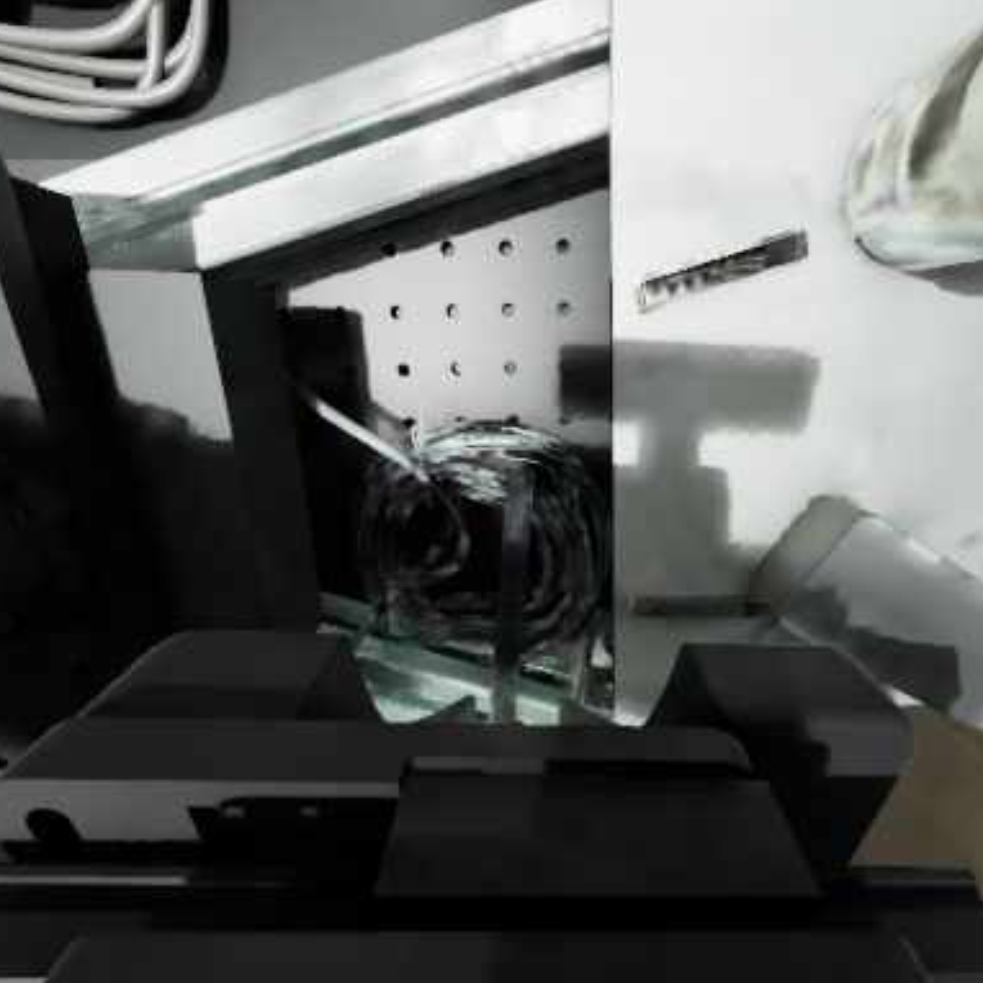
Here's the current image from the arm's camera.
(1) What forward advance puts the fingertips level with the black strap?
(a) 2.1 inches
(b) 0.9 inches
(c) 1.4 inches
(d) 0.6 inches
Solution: (a)
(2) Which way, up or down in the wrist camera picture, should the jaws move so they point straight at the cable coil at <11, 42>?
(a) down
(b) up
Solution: (b)
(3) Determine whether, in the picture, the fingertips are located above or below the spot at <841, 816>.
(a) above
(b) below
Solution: (a)
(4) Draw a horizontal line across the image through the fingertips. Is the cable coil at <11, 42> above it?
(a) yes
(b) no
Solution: (a)
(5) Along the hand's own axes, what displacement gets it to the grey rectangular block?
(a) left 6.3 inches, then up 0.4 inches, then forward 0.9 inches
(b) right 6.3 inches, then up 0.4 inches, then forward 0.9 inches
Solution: (b)
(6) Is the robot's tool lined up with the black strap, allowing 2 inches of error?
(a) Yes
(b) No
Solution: (a)
